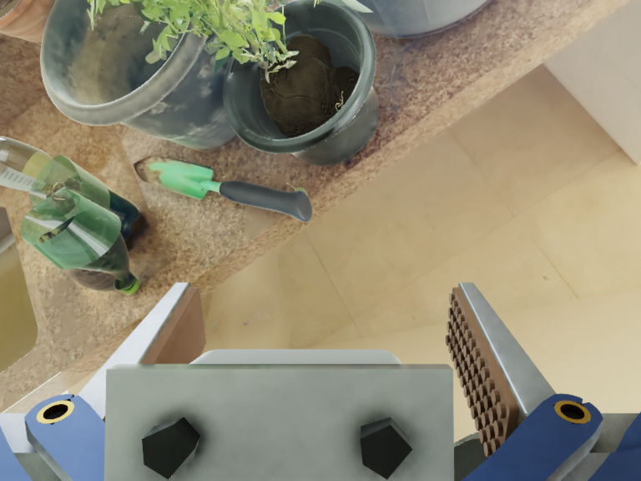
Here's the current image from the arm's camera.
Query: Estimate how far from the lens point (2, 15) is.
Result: The camera is 735 mm from point (2, 15).
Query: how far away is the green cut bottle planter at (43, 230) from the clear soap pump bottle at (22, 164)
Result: approx 236 mm
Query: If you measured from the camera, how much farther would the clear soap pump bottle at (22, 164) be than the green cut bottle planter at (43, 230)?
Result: 162 mm behind.
